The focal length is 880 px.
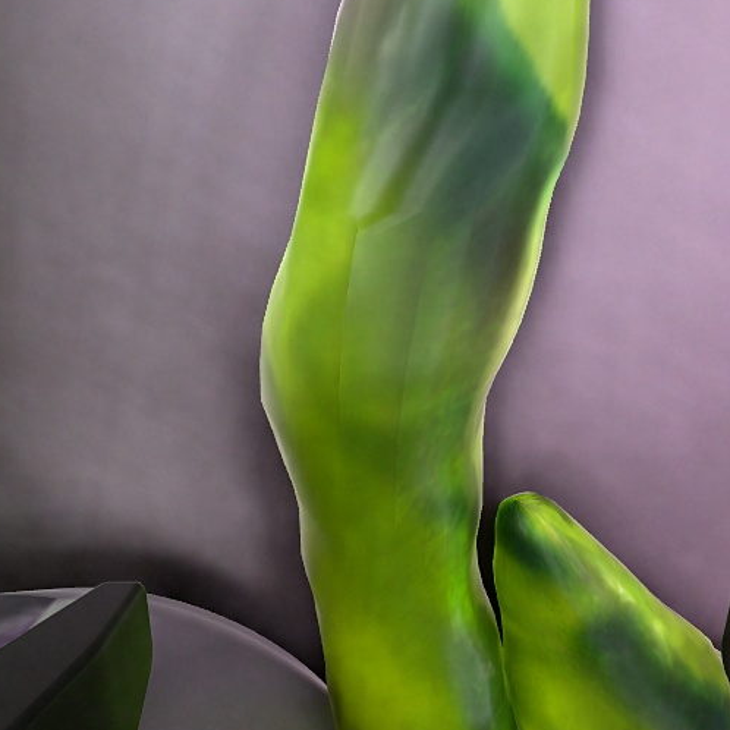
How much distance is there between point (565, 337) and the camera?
14.0cm

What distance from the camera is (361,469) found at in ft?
0.375

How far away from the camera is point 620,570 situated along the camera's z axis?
0.143m

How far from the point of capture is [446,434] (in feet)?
0.396

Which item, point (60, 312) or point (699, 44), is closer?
point (699, 44)

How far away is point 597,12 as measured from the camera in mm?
111

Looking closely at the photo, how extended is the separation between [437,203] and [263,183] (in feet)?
0.142

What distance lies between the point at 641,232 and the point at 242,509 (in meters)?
0.092

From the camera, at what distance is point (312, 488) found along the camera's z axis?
121 mm

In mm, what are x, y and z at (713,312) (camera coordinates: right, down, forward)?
(53, -8, 133)

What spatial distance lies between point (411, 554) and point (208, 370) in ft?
0.166

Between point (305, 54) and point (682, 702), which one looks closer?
point (305, 54)

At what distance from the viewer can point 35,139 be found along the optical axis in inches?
5.27

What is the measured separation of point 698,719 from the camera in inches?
5.77

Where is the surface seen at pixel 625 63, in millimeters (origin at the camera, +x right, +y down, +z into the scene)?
(34, -40, 114)

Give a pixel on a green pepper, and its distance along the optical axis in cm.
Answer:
(487,148), 9.7 cm

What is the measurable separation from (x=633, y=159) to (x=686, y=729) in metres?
0.092

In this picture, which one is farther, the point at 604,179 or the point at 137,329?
the point at 137,329
